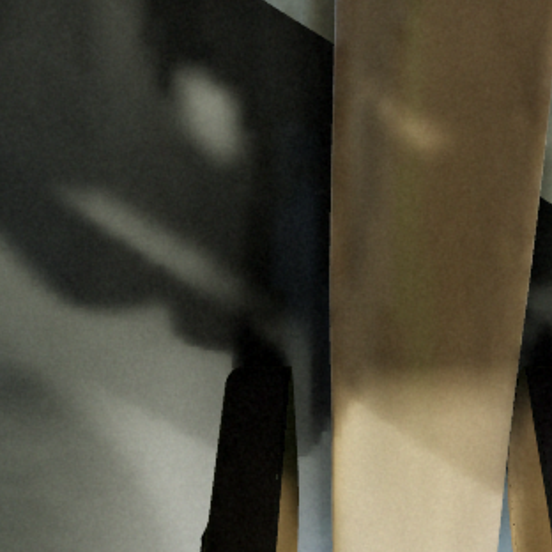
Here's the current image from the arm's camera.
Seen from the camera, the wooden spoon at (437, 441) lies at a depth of 11 centimetres.
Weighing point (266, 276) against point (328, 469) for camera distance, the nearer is point (266, 276).
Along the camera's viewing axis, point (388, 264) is 9 centimetres out.
